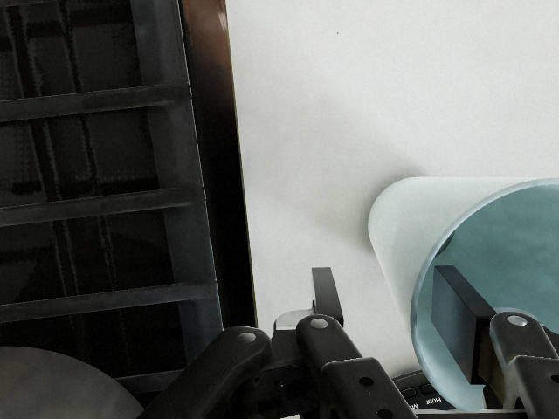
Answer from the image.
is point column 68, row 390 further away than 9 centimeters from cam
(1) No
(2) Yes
(2)
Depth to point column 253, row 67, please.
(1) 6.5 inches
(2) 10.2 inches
(2)
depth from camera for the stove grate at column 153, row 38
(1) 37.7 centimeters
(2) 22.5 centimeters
(2)
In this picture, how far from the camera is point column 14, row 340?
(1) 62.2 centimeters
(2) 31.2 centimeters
(2)
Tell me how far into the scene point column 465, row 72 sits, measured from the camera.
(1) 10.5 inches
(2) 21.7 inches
(1)
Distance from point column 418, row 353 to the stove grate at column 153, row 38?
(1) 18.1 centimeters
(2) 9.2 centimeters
(1)
